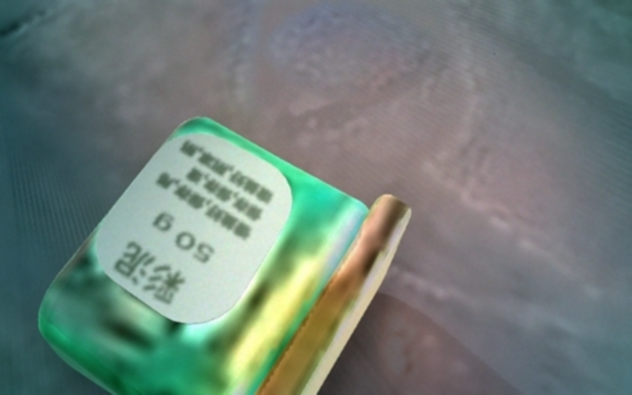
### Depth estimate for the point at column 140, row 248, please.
0.161 metres.

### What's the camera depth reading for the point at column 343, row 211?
0.169 metres.

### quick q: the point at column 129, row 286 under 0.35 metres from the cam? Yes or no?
Yes.

